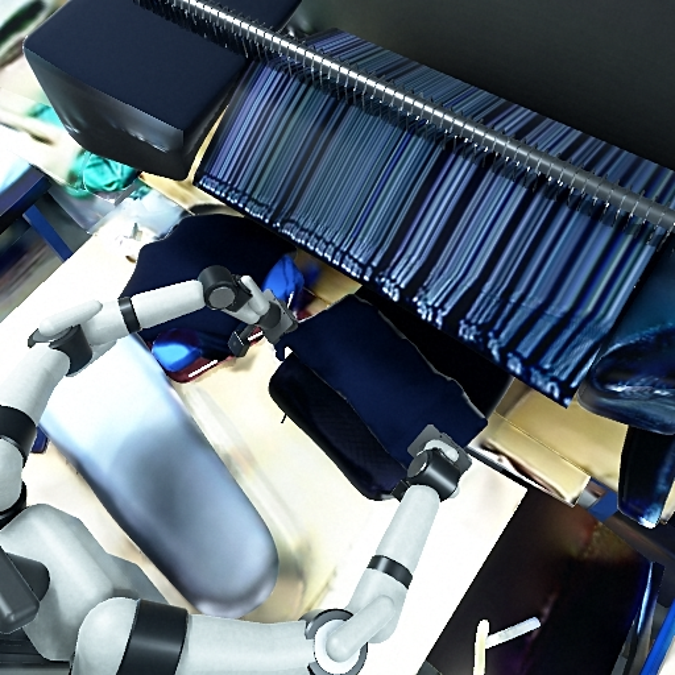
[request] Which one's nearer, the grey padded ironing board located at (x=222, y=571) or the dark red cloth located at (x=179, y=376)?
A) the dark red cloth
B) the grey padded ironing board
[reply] B) the grey padded ironing board
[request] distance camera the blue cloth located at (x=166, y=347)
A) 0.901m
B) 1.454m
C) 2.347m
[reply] B) 1.454m
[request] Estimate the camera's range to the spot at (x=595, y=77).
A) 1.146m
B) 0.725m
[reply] A) 1.146m
